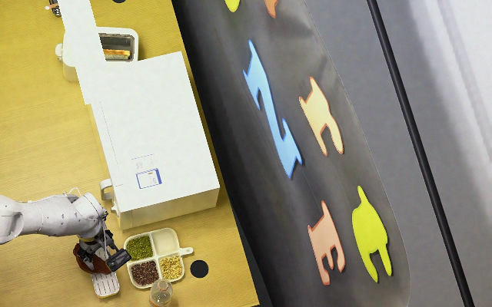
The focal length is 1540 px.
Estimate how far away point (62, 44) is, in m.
4.58
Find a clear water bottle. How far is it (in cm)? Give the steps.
Pixel: (157, 294)
Edges: (150, 292), (172, 292)
Size in the image = 172 - 150 = 22 px
True size ≈ 6.6 cm
Depth = focal length × true size / size in the image = 1540 × 6.6 / 22 = 462.0 cm
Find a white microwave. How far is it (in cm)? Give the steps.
Pixel: (131, 125)
Edges: (127, 63), (167, 218)
Size in the image = √((167 - 127)² + (218 - 63)²) = 160 px
True size ≈ 46.9 cm
Depth = focal length × true size / size in the image = 1540 × 46.9 / 160 = 451.4 cm
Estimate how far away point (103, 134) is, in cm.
438.7
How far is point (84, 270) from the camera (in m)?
4.46
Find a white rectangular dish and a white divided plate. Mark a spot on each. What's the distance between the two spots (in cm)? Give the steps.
White rectangular dish: at (116, 283), depth ≈ 452.1 cm
White divided plate: at (166, 242), depth ≈ 457.1 cm
Difference across the image ≈ 18.7 cm
Depth difference = 457.1 - 452.1 = 5.0 cm
Straight-line distance = √(difference across the image² + depth difference²) = √(18.7² + 5.0²) = 19.4 cm
